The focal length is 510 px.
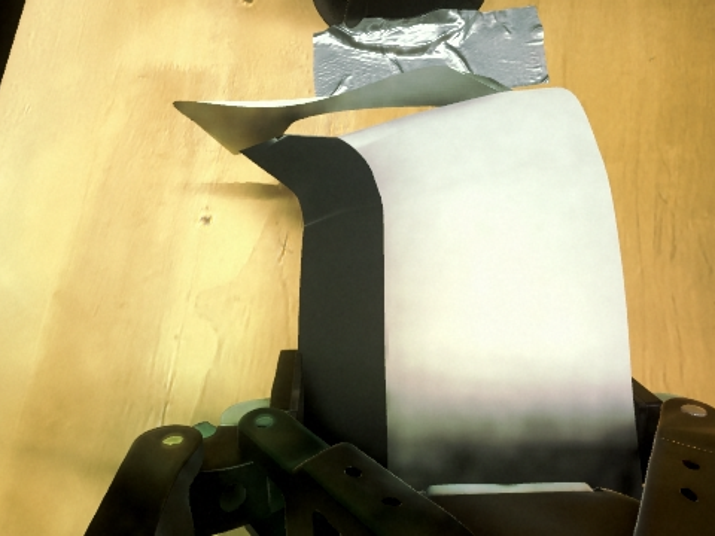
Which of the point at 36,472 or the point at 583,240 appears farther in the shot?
the point at 36,472

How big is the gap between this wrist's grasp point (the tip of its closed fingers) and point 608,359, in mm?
59

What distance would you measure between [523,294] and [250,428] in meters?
0.074

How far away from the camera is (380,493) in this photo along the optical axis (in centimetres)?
8.1

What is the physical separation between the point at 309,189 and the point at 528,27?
0.180m

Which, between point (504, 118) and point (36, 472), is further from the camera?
point (36, 472)

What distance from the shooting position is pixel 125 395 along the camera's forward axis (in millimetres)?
254

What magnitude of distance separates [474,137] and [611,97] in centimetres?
15.8

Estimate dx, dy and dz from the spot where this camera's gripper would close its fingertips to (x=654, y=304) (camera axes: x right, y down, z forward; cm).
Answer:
(11.6, -1.3, 7.7)

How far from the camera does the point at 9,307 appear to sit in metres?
0.269

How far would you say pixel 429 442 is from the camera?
0.129 m

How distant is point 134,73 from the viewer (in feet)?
0.971

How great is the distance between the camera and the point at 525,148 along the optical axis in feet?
0.478

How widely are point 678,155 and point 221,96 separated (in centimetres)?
24.3

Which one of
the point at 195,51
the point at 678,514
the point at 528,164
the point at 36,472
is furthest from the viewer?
the point at 195,51

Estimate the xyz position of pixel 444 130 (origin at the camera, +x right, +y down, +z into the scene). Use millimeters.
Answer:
(27, -43, 161)

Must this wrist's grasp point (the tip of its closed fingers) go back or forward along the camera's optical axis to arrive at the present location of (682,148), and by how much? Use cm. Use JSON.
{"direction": "forward", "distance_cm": 9.2}

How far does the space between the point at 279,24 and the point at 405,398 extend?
0.811ft

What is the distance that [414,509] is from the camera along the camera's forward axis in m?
0.077

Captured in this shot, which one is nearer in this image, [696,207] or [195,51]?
[696,207]

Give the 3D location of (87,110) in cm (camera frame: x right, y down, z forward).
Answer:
(-16.1, -9.3, 29.3)

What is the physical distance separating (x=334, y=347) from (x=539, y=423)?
0.056 meters

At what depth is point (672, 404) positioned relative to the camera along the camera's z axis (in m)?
0.119

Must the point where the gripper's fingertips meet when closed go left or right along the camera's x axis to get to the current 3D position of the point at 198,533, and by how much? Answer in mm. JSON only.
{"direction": "left", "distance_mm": 55}

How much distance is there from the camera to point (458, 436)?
0.127 metres

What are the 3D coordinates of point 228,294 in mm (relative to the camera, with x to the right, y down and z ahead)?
(-68, 14, 262)

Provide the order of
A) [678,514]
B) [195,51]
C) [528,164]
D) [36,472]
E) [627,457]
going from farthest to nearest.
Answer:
[195,51]
[36,472]
[528,164]
[627,457]
[678,514]
